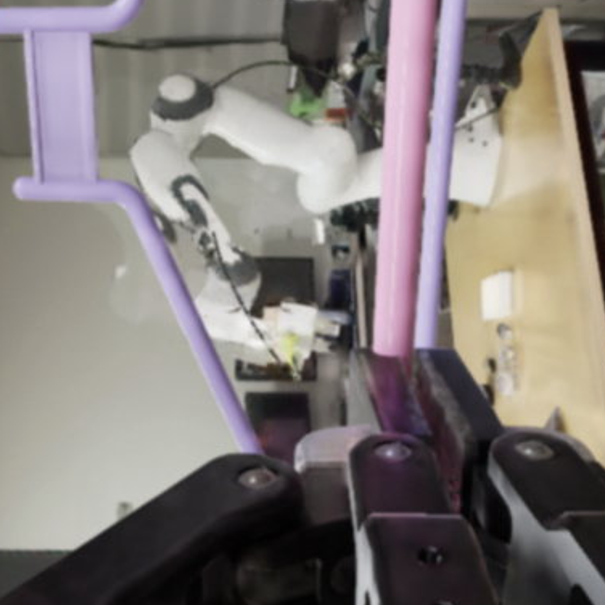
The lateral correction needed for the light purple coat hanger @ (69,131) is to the left.
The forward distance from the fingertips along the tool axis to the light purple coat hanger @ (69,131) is 13 centimetres.
